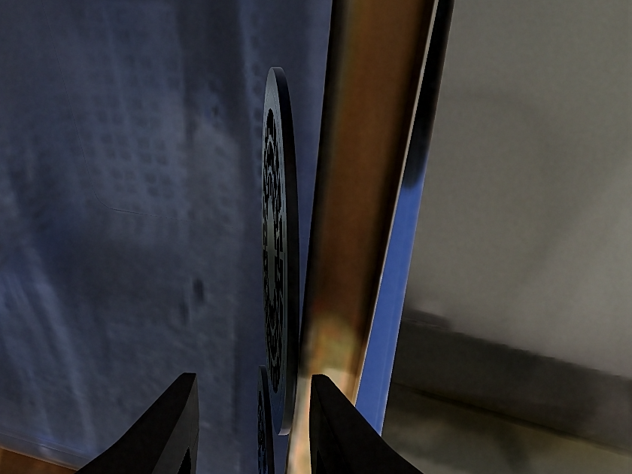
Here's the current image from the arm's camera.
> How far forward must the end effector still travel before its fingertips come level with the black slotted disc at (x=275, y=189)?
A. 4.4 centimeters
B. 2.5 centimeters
A
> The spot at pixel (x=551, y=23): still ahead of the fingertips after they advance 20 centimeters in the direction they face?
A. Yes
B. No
A
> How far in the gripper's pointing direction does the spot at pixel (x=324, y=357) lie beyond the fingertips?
2.1 centimeters.
